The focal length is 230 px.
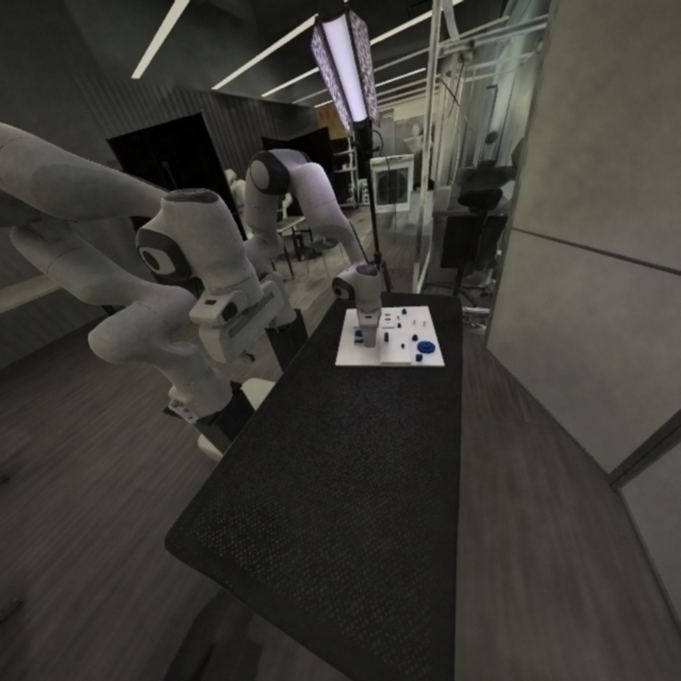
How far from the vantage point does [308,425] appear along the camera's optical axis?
70.1cm

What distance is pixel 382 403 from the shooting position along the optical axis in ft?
2.38

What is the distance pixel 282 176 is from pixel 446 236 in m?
1.81

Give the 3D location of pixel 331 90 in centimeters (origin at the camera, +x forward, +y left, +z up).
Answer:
(54.2, 2.1, 57.6)

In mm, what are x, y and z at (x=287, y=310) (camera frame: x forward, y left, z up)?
(1102, 247, 142)

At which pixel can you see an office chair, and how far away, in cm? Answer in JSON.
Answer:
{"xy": [463, 247], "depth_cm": 202.4}

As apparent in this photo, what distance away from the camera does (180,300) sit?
62.3 cm

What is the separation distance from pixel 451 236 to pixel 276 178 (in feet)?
6.02

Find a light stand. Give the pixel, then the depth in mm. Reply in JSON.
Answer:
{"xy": [339, 43], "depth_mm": 452}

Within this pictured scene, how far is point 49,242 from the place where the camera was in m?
0.50

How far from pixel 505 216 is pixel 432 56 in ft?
3.57

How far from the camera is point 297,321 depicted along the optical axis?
117.2cm

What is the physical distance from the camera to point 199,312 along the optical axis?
0.38 m

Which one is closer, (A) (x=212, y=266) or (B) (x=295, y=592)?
(A) (x=212, y=266)

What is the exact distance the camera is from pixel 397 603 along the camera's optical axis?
16.12 inches

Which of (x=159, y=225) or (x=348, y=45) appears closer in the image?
(x=159, y=225)

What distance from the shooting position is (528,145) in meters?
1.06

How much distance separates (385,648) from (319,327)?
917 mm

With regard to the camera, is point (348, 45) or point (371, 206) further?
point (371, 206)
